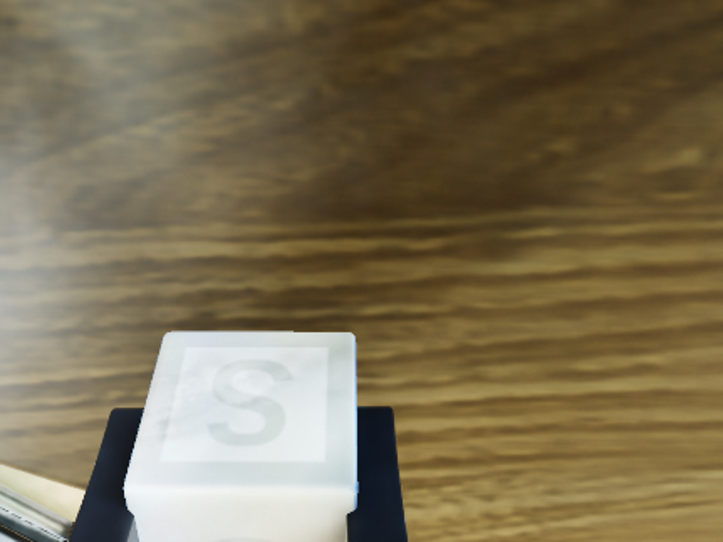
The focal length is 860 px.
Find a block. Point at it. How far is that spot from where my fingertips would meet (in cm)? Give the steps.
Where the fingertips would meet: pixel (258, 452), depth ≈ 12.9 cm
Block: pixel (212, 427), depth ≈ 11.2 cm
Ahead = object depth − fingertip depth = 11.2 − 12.9 = -1.7 cm
Right of the fingertips ≈ -0.4 cm
Down from the fingertips ≈ -0.8 cm
Straight-line distance = √(ahead² + right² + down²) = √((-1.7)² + (-0.4)² + (-0.8)²) = 1.9 cm
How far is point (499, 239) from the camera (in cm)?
14.5
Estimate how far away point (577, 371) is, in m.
0.160
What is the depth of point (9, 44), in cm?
12.6
